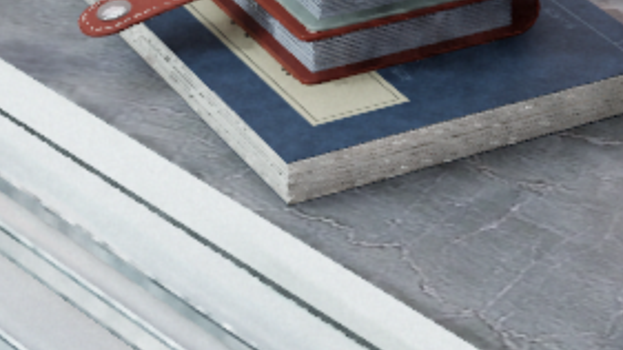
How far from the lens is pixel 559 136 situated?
2.254ft

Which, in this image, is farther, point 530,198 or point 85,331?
point 530,198

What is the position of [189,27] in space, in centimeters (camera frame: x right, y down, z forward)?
(-3.7, -4.5, 72.6)

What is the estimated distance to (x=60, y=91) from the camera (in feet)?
2.37

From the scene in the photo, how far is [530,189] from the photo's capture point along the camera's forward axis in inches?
26.00

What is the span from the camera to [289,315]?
0.65 meters

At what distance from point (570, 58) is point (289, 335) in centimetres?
13.0

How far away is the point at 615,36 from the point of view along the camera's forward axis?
0.71 metres

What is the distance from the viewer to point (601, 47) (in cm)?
70.5

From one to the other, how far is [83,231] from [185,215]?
3.1 centimetres

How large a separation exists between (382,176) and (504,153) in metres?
0.04

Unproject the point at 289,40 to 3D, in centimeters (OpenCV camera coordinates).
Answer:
(-0.7, -4.0, 70.3)

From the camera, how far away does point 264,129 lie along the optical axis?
66.7cm

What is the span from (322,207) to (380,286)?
0.04 metres

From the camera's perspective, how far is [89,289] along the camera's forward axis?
2.059 ft

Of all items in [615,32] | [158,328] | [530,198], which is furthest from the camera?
[615,32]

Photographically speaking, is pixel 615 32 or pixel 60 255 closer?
pixel 60 255

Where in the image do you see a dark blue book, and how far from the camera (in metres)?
[431,125], 0.666 metres
